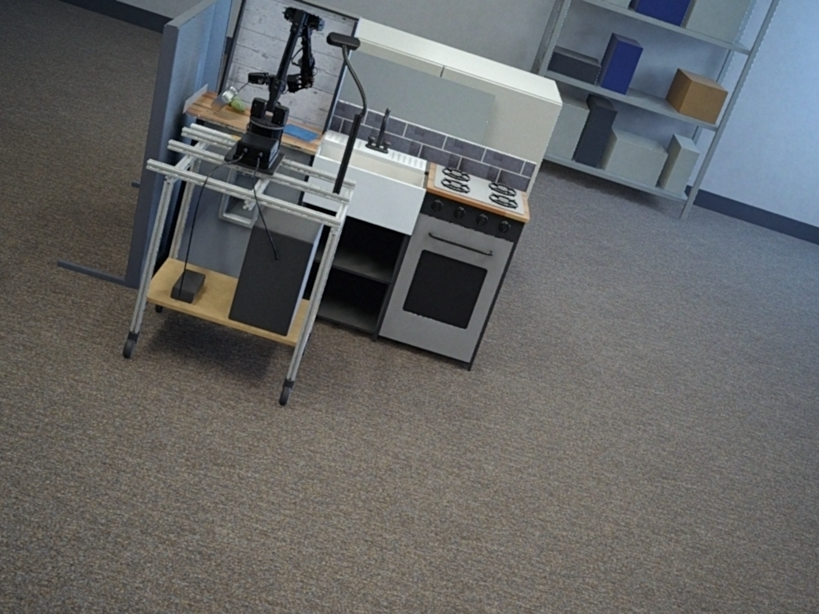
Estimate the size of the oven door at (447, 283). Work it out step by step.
True size ~ 40.9 cm
Edge pixels: (425, 349), (466, 227)
Size in pixels = sqrt((466 - 425)**2 + (349 - 227)**2) = 129 px
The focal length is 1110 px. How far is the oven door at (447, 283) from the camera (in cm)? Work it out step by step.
Distance from the camera = focal length * true size / size in pixels = 1110 * 40.9 / 129 = 351.9 cm
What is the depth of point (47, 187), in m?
3.73
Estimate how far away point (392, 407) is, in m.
3.06
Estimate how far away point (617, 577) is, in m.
2.64
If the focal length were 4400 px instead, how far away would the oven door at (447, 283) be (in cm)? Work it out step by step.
Distance from the camera = focal length * true size / size in pixels = 4400 * 40.9 / 129 = 1395.0 cm
